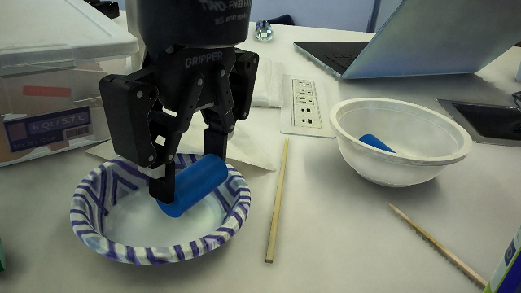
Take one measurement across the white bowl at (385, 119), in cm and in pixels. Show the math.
Real size ~ 13.0 cm
Edge pixels: (335, 133), (466, 155)
Size in pixels = sqrt((466 - 335)**2 + (155 - 133)**2) = 133 px
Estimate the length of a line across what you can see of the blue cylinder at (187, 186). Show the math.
Real size ~ 6.6 cm
Edge pixels: (161, 208), (222, 160)
Size in pixels = sqrt((222 - 161)**2 + (208 - 160)**2) = 78 px
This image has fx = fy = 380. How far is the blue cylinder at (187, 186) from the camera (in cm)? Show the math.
Distance = focal length * real size / size in pixels = 380 * 6.6 / 78 = 32.2 cm
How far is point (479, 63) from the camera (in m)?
0.787
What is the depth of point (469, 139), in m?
0.410
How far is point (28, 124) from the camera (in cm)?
38.8
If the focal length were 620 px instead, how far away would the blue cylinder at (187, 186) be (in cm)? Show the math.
Distance = focal length * real size / size in pixels = 620 * 6.6 / 78 = 52.5 cm
